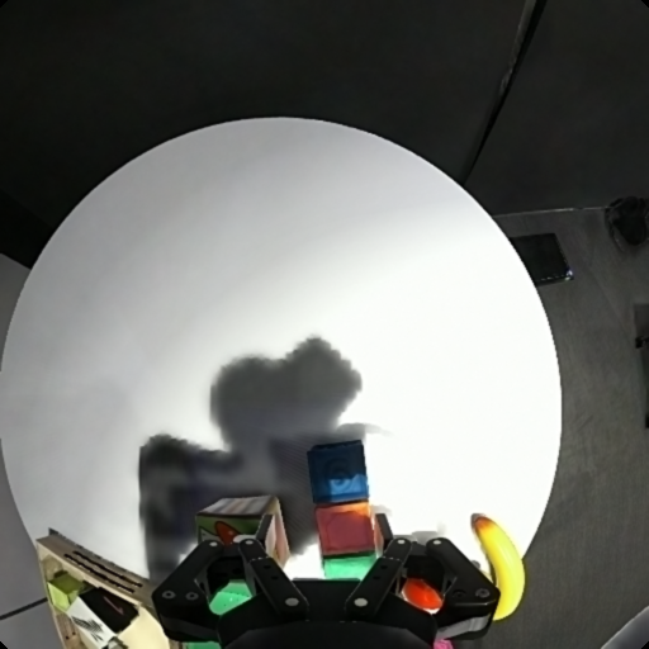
Prompt: The spot at <477, 115> is it farther from camera than the yellow banana at <510, 595>? True or false?
Response: true

Prompt: The spot at <24, 497> is it farther from camera than the blue block at <347, 474>? True or false?
Response: true

Prompt: The spot at <244, 173> is it farther from camera than the spot at <209, 105>? True or false?
Response: false

